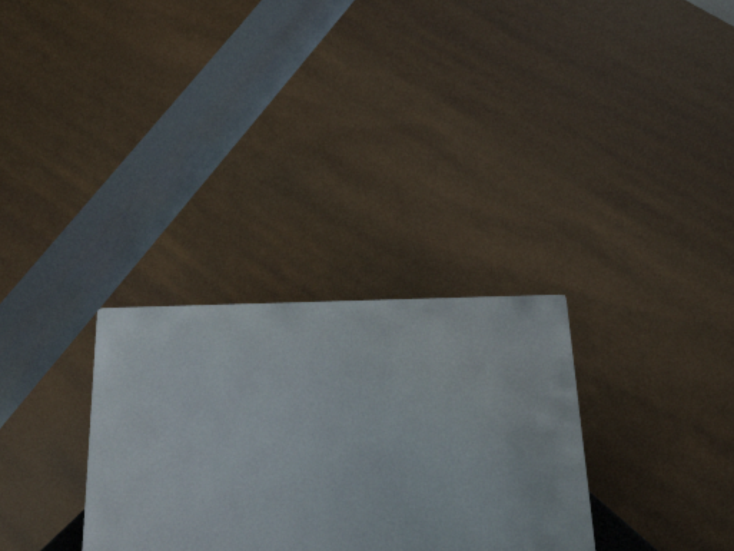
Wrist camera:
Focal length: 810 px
The point at (733, 331) closer than the point at (259, 414)?
Answer: no
does the point at (367, 296) exceed 7 cm in distance from the camera
Answer: yes
Depth of the point at (191, 140) from the viewer? Give it in centimeters. No need to be exact. Number only.
Answer: 18
Find the depth of the point at (462, 281). Give it in centimeters. No need to be exact. Number only.
Answer: 18
I want to know how far the point at (439, 221) is from the point at (259, 414). Give it in centimeters. No need to be exact. Number only.
Answer: 10
If I'm looking through this camera, how far away is the point at (150, 37)? Give it in centimeters. No need to be exact. Number only.
Answer: 19
In this picture, how far from the camera is the point at (439, 221)? Give it in centimeters. No need to be exact. Number only.
Answer: 18
